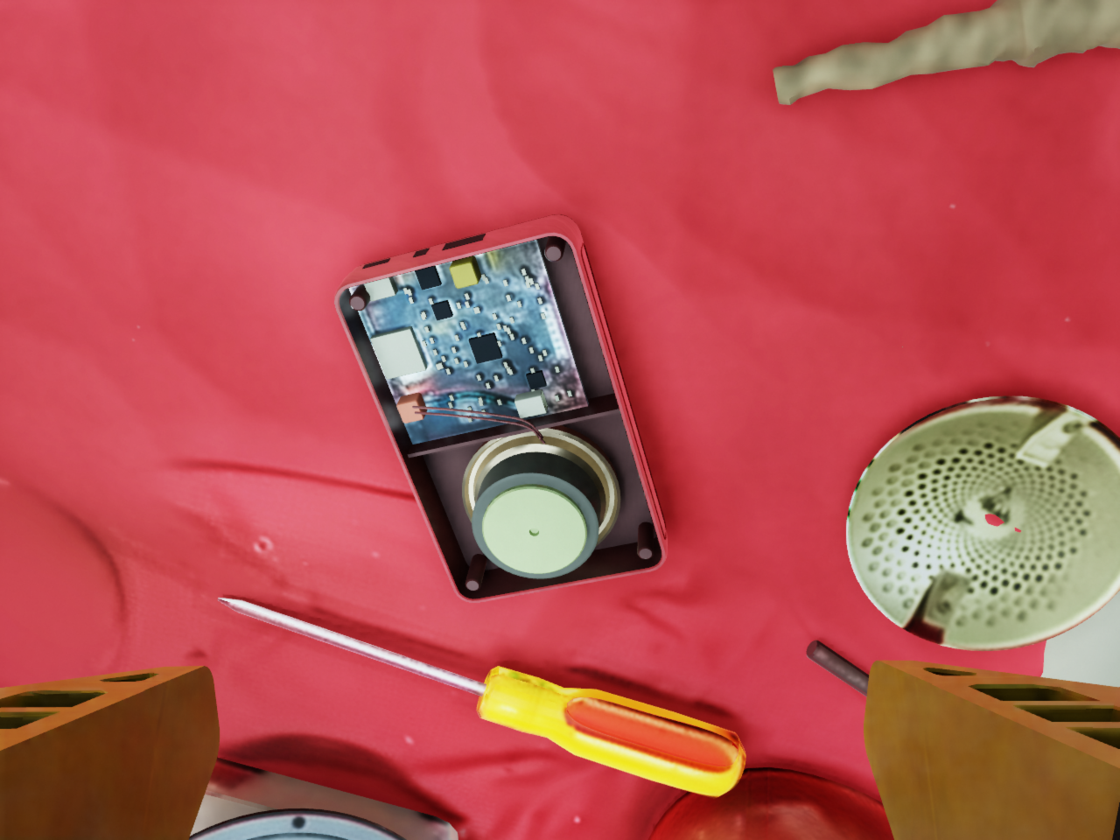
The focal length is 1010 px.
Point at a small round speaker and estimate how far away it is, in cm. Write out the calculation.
Location: (549, 514)
Endpoints: (469, 520), (619, 487)
Apparent span = √((619 − 469)² + (520 − 487)²) = 154 px
True span ≈ 4.7 cm
Depth = focal length × true span ÷ apparent span = 1010 × 4.7 ÷ 154 = 30.8 cm
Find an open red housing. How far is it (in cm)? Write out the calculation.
Location: (492, 337)
Endpoints: (394, 450), (625, 383)
Apparent span = √((625 − 394)² + (450 − 383)²) = 241 px
True span ≈ 7.1 cm
Depth = focal length × true span ÷ apparent span = 1010 × 7.1 ÷ 241 = 29.8 cm
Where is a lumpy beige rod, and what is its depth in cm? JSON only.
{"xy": [1014, 24], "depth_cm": 22.8}
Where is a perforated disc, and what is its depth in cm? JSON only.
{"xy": [980, 573], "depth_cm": 31.5}
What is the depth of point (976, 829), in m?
0.113
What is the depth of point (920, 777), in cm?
12.9
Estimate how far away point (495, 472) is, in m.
0.295
